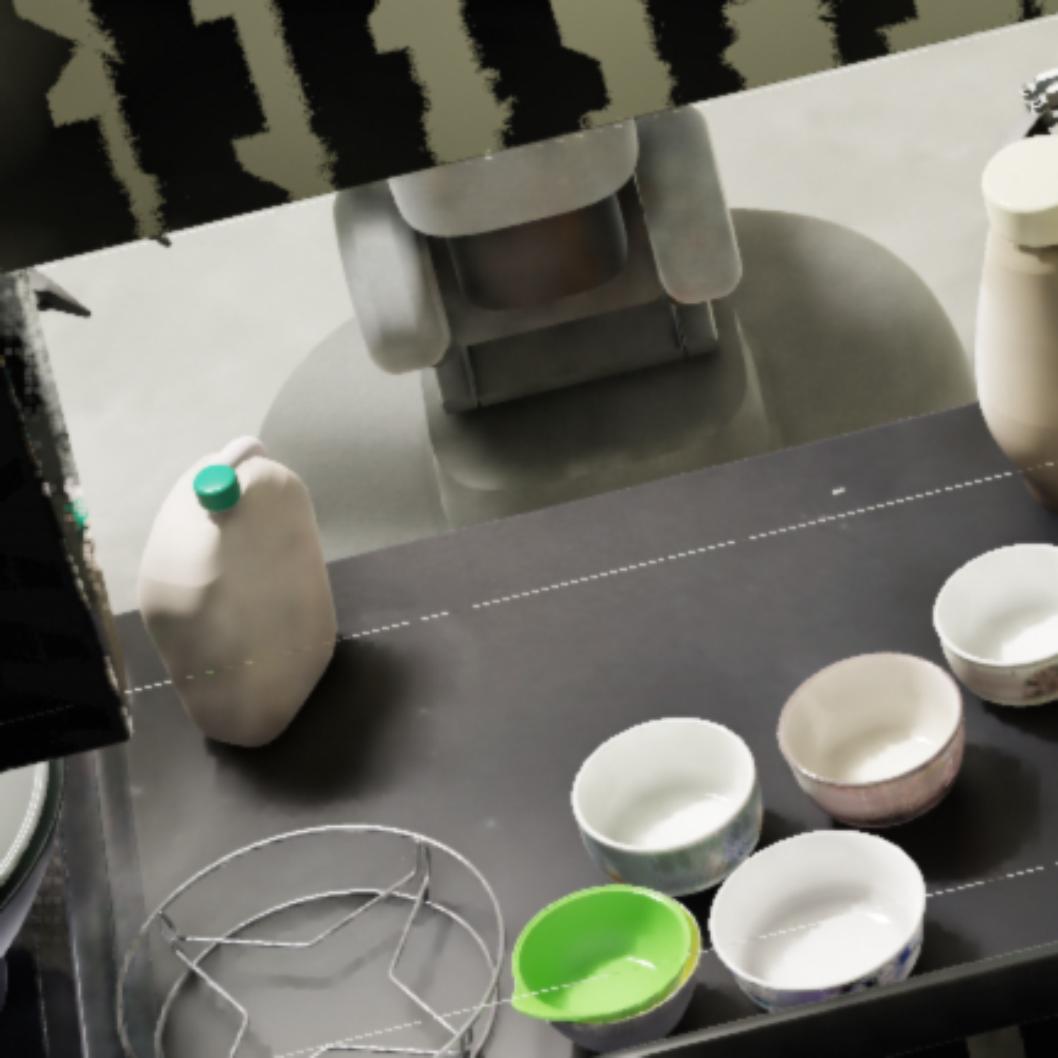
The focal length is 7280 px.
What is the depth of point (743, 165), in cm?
609.6
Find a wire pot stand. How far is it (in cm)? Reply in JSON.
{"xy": [464, 1051], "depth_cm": 428.5}
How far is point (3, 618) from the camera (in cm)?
392.6
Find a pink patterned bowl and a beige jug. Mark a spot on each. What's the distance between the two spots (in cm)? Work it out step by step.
Pink patterned bowl: at (851, 762), depth ≈ 442.7 cm
Beige jug: at (228, 515), depth ≈ 445.3 cm
Offset in the image plane ≈ 40.9 cm
Depth offset = 445.3 - 442.7 = 2.6 cm
Distance = sqrt(offset in the image plane^2 + depth offset^2) = sqrt(40.9^2 + 2.6^2) = 41.0 cm
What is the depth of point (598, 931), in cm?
432.4
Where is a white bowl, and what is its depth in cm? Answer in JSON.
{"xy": [1010, 601], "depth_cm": 449.9}
